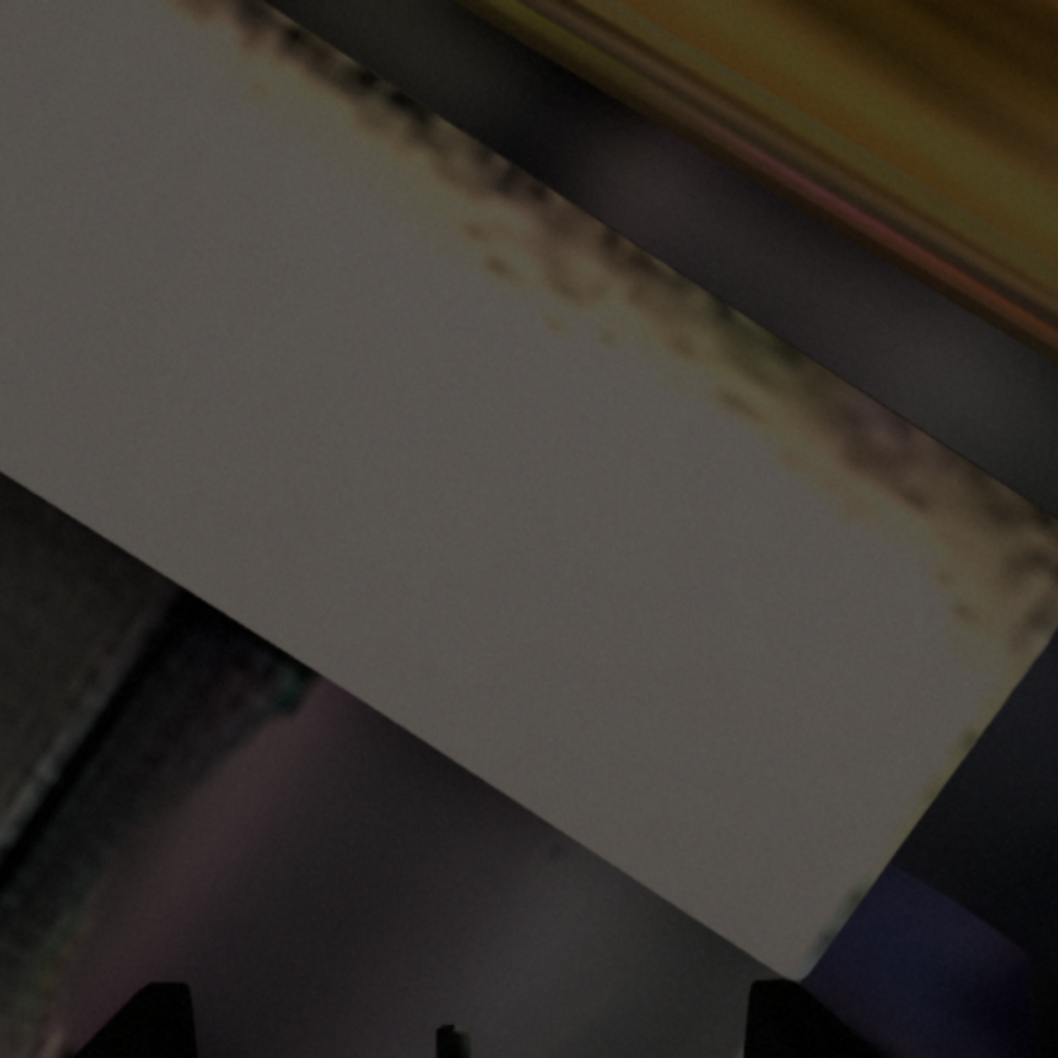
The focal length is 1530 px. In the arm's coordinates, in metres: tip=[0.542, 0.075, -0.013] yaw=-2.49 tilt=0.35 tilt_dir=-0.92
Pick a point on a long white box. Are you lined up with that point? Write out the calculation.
Long white box: pixel (706, 713)
Where the gripper would land: (459, 789)
Gap right in the image ≈ 0.024 m
Gap up in the image ≈ 0.015 m
Image right, in the arm's axes = (cos(yaw), sin(yaw)) = (cos(-2.49), sin(-2.49)) = (-0.795, -0.606)
Image up, in the arm's axes = (-sin(yaw), cos(yaw)) = (0.606, -0.795)
Move = gap right × image right + gap up × image up = 0.024 × (-0.795, -0.606) + 0.015 × (0.606, -0.795) = (-0.010, -0.026) m
Goal = tip + move = (0.542, 0.075) + (-0.010, -0.026) = (0.532, 0.049) m
Distance to move = √((-0.010)² + (-0.026)²) = 0.028 m
Lined up (within 0.02 m)? 0.028 ≥ 0.02, so no
